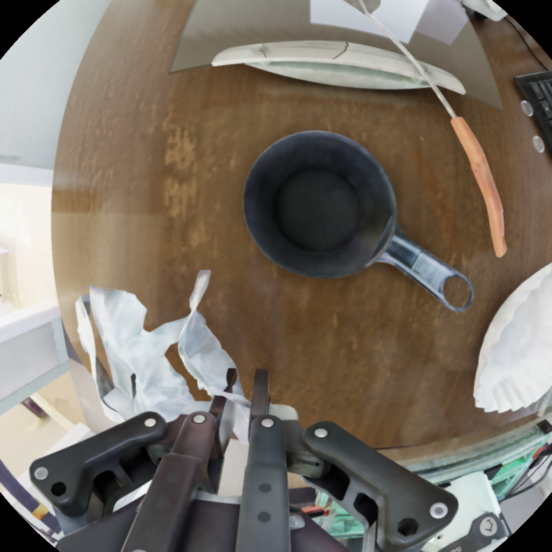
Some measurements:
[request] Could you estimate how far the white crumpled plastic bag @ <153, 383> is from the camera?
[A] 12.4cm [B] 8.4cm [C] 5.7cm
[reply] [A]
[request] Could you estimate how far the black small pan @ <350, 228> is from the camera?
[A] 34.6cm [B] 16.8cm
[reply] [B]
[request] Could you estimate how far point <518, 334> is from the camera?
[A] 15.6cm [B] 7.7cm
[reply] [A]
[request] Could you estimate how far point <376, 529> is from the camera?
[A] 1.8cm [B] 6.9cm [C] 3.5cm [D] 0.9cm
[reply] [C]
